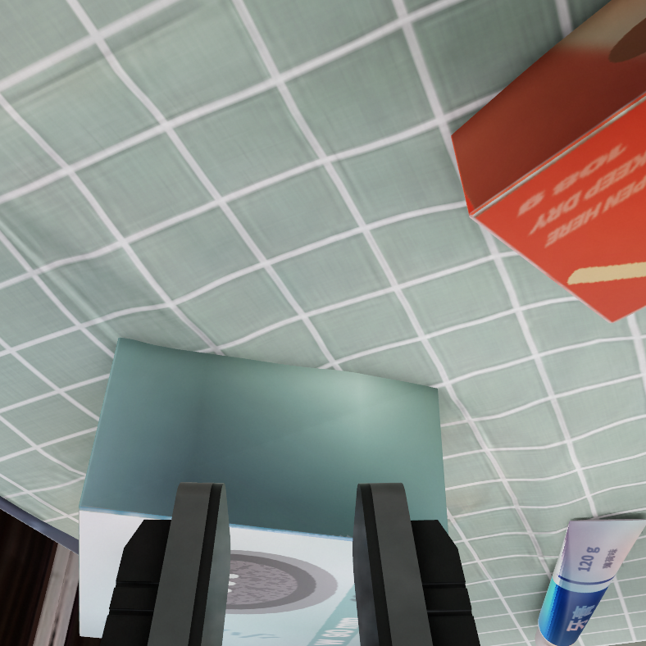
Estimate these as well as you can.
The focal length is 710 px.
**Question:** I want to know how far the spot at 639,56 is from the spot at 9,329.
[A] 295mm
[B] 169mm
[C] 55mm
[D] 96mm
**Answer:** A

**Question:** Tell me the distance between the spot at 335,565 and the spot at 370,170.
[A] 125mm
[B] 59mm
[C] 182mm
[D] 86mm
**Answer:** C

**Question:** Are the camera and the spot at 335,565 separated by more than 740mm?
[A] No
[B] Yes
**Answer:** A

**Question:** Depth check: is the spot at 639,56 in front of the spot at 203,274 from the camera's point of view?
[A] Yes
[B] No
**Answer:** A

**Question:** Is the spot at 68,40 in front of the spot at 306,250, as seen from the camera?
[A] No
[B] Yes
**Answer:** B

